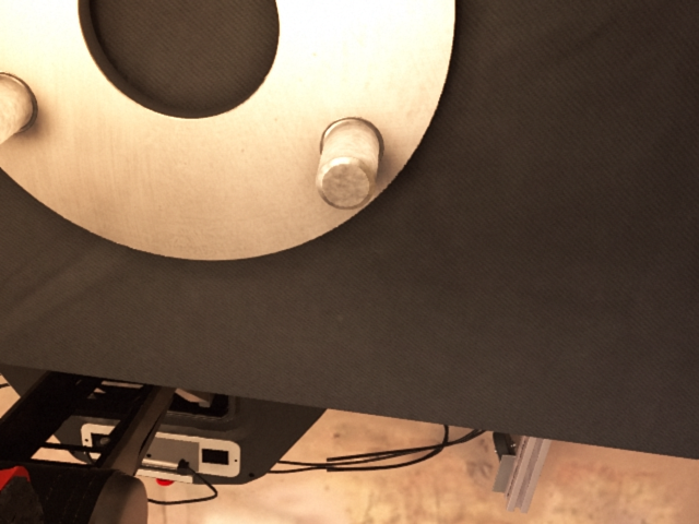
Q1. From the tips of the fingers, how far forward along the approach axis is pixel column 226, row 309?
A1. 14.0cm

Q2. How far should the hand move laterally to line up with pixel column 226, row 309?
A2. left: 4.8cm

Q3. Does pixel column 440, row 16 sit on the left-hand side of the gripper in this picture? (Y/N)
A3. N

Q4. how much further does the gripper need to advance to be level with pixel column 440, row 16
A4. 11.6cm

Q5. Is the robot's tool lined up with pixel column 403, row 79, allowing 5cm of error? (Y/N)
A5. Y

